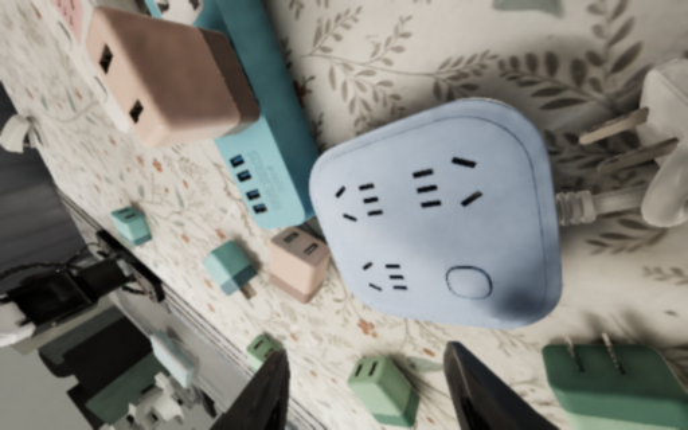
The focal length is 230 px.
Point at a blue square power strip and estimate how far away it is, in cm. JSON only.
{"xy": [480, 174], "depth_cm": 7.9}
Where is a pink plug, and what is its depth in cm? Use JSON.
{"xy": [296, 277], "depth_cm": 16.6}
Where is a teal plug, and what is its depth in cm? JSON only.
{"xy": [235, 277], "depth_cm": 22.3}
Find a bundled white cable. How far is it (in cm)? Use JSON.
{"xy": [668, 194], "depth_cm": 5.8}
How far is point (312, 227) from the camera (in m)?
0.177
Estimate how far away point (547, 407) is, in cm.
14.1
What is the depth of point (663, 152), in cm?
6.5
